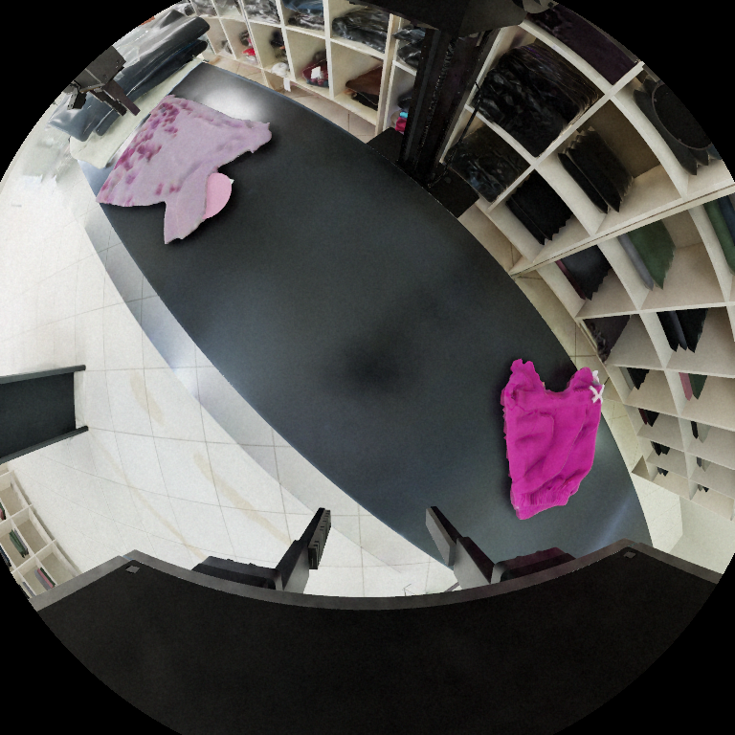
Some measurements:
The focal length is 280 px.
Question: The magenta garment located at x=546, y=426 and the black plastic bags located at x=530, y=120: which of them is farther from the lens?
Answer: black plastic bags

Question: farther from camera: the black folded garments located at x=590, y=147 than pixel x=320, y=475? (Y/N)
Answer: N

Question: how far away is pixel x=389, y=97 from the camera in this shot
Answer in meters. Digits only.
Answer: 0.771

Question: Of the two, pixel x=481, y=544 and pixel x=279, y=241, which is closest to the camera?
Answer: pixel x=279, y=241

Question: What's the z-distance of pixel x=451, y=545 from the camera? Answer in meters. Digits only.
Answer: 0.106

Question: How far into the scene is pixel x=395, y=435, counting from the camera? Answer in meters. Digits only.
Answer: 0.319

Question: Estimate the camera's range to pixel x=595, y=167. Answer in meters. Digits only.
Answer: 0.527

